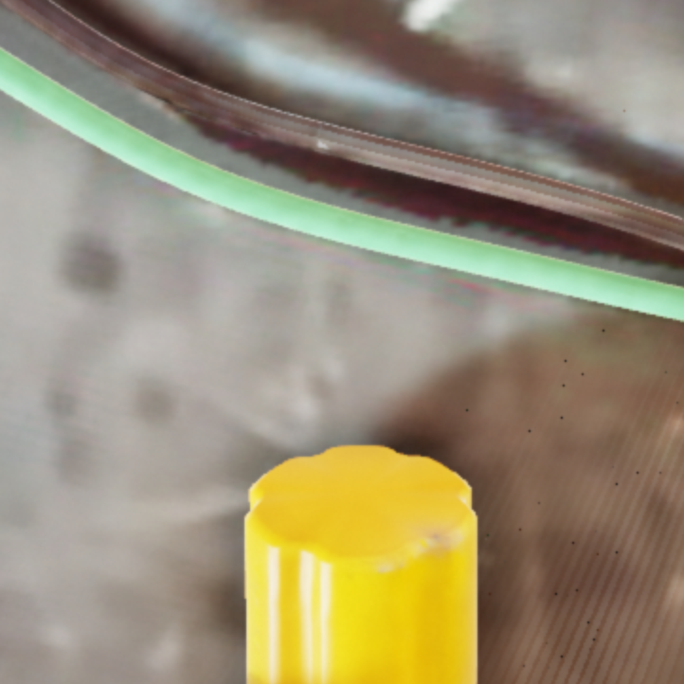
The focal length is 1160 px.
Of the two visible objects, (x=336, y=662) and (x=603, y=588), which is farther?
(x=603, y=588)

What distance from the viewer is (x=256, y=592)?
0.361 ft

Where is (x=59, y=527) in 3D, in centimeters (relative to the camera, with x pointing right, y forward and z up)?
(-3.1, 13.0, -2.1)

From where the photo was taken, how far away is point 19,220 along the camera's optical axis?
0.12 meters

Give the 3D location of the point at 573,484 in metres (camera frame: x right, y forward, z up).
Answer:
(0.025, 0.127, -0.016)

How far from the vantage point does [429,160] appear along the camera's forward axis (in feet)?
0.36

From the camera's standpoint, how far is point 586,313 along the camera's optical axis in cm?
11.9

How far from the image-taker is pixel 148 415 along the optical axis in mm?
125

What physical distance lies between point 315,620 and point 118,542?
1.31 inches

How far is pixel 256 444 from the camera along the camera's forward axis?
12.6 centimetres

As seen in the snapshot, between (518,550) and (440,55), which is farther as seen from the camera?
(518,550)

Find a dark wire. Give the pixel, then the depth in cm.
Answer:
(311,129), 11.0 cm

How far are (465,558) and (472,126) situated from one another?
4.1 centimetres

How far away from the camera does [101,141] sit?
106 mm

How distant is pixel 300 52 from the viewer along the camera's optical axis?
0.11 metres

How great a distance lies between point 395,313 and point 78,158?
0.04 m

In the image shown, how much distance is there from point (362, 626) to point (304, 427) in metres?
0.03
